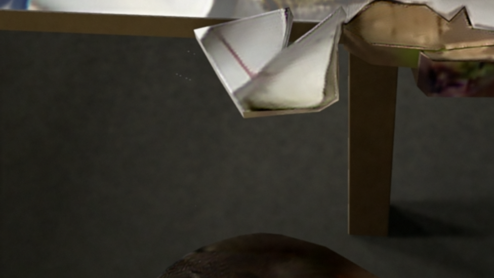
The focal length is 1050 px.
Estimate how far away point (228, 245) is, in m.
0.72
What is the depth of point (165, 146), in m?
1.42
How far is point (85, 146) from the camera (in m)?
1.42
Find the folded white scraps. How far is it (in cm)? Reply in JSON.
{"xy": [247, 70], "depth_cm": 54.6}
